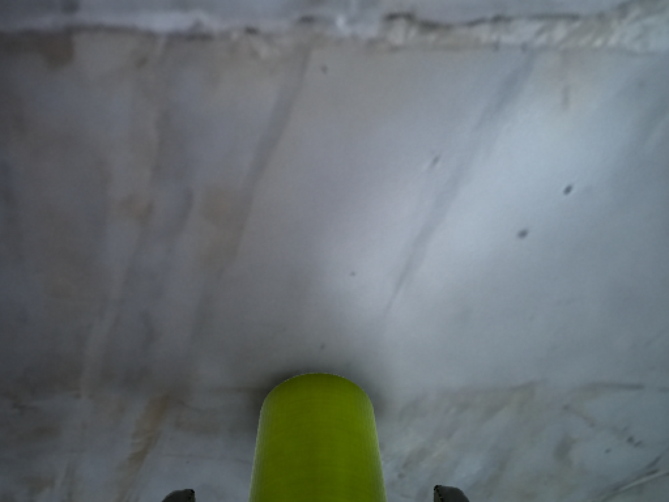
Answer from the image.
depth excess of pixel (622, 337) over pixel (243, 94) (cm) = 2.8
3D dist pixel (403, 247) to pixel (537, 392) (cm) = 5.6
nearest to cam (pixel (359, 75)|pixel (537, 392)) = pixel (359, 75)
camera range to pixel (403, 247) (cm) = 9.5
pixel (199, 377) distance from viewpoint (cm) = 10.8
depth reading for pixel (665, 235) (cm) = 9.6
